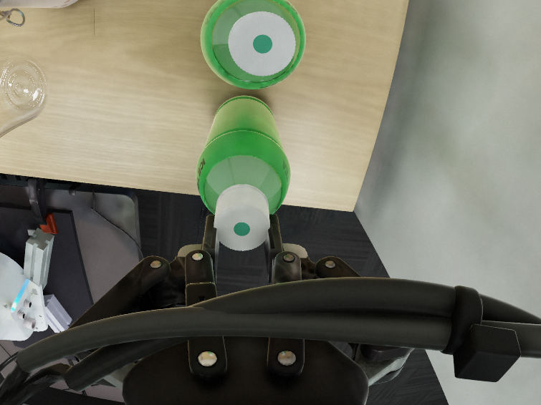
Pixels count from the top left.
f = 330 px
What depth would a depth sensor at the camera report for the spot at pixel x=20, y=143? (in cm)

33.8 centimetres

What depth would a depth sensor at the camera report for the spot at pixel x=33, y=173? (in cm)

36.1 centimetres

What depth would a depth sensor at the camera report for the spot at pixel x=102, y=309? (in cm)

11.2 centimetres

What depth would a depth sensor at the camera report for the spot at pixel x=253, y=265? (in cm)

151.6 centimetres

